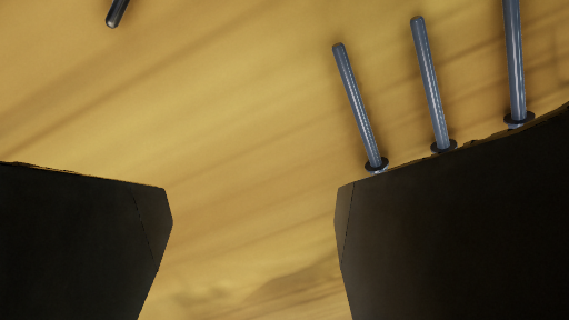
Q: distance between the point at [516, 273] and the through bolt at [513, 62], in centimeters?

12.8

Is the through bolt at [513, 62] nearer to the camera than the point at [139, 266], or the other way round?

point at [139, 266]

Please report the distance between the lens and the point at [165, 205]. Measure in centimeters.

8.2

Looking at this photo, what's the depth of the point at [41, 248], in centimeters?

4.2

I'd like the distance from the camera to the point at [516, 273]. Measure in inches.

0.9

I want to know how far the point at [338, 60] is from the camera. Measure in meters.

0.125

